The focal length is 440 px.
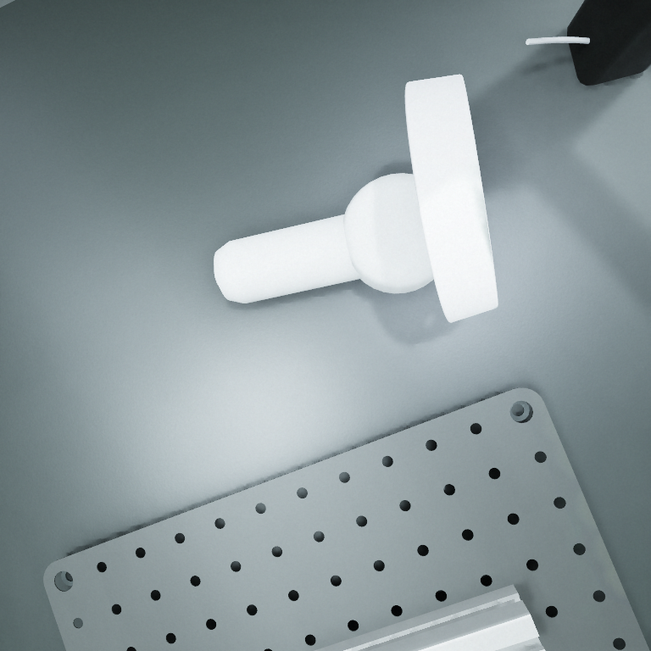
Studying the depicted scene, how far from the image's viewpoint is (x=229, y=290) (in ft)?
0.772

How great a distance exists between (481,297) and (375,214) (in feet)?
0.244

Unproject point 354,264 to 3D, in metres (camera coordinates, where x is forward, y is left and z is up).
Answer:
(0.224, -0.015, 0.032)

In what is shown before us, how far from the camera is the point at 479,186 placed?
14.6cm

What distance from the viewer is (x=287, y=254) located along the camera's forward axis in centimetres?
22.6

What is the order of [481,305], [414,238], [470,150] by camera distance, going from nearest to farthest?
[470,150] → [481,305] → [414,238]

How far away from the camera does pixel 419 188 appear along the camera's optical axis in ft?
0.490

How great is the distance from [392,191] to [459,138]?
0.072 metres

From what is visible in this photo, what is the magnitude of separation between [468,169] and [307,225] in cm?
10.4

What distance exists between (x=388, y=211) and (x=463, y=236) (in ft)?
0.239

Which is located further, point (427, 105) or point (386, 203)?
point (386, 203)

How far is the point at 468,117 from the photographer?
149 millimetres

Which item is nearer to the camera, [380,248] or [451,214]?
[451,214]

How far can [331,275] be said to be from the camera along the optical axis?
0.757 feet

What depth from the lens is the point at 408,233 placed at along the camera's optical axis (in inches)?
8.52

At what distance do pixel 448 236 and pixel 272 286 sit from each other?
10.8cm

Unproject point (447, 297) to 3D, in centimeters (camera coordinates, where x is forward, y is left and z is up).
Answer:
(16.8, -4.7, 1.1)

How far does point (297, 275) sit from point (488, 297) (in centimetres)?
9.9

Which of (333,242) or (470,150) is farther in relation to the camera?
(333,242)

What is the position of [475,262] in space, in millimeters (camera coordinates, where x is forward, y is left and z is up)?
(157, -54, 23)

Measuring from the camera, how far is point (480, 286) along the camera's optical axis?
0.540 ft

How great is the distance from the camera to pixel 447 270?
159mm

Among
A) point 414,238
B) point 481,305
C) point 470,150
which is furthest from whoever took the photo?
point 414,238
